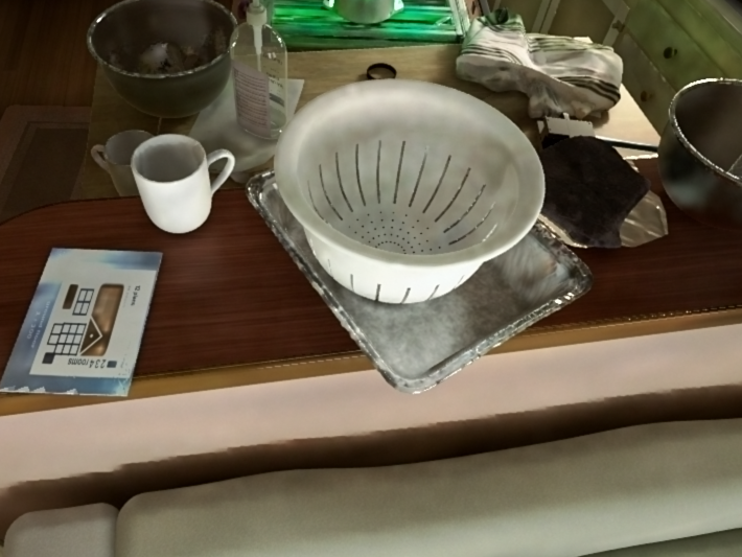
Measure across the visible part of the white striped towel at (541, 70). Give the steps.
Actual span ≈ 32.6 cm
Edges: (463, 41), (619, 100)
Span in pixels = √((619 − 463)² + (100 − 41)²) = 167 px
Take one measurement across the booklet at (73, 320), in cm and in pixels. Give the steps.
Actual span ≈ 13.2 cm
Edges: (29, 309), (142, 337)
Span in pixels = √((142 − 29)² + (337 − 309)²) = 116 px
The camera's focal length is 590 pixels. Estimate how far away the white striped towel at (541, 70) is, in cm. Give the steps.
Depth = focal length × actual span / span in pixels = 590 × 32.6 / 167 = 115.2 cm
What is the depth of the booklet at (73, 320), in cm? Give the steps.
Depth = focal length × actual span / span in pixels = 590 × 13.2 / 116 = 67.1 cm
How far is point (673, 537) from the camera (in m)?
1.134
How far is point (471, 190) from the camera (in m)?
0.687
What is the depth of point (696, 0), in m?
1.496
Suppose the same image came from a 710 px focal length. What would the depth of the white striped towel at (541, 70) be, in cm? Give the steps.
Depth = focal length × actual span / span in pixels = 710 × 32.6 / 167 = 138.6 cm
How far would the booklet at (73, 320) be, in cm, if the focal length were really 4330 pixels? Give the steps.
Depth = focal length × actual span / span in pixels = 4330 × 13.2 / 116 = 492.7 cm
